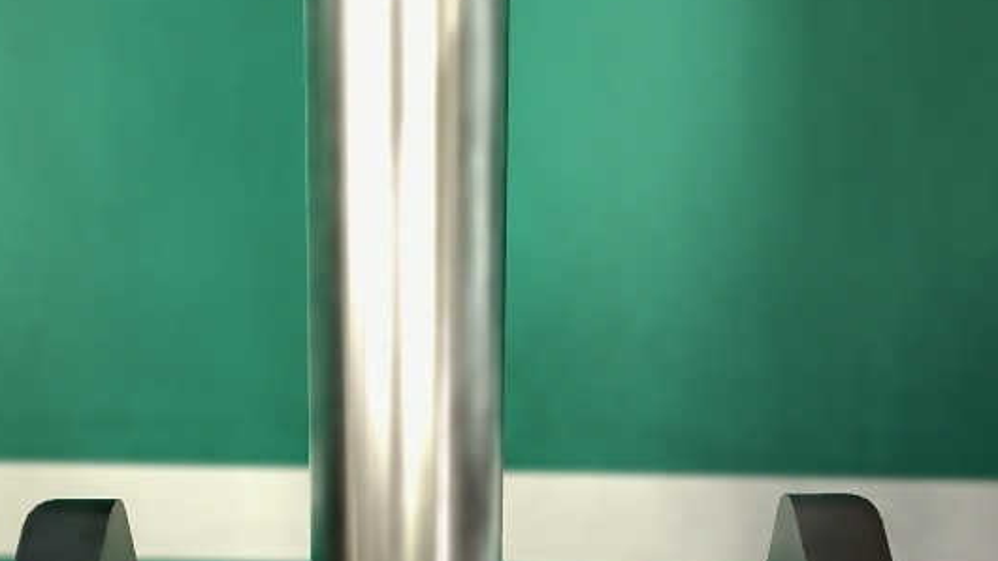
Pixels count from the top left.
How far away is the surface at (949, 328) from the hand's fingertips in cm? about 9.6 centimeters
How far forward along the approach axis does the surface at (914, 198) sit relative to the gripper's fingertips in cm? about 7.1 centimeters
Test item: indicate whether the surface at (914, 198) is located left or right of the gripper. right
